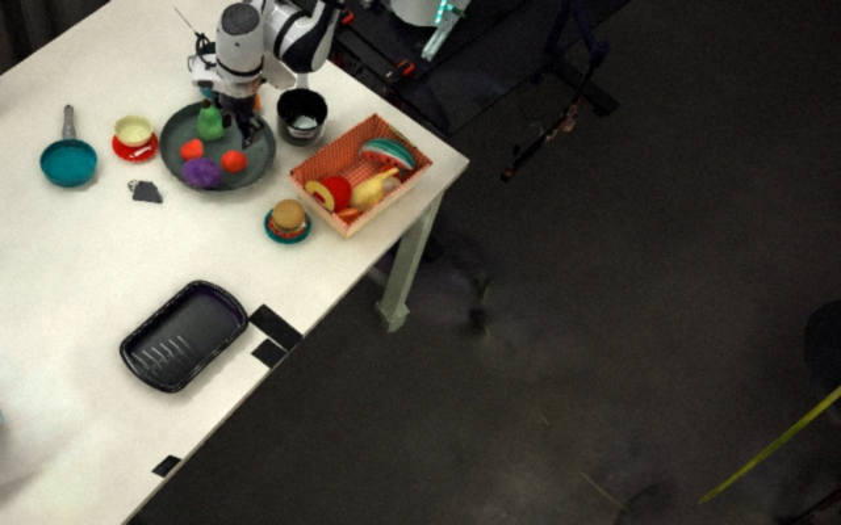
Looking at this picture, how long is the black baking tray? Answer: 0.25 metres
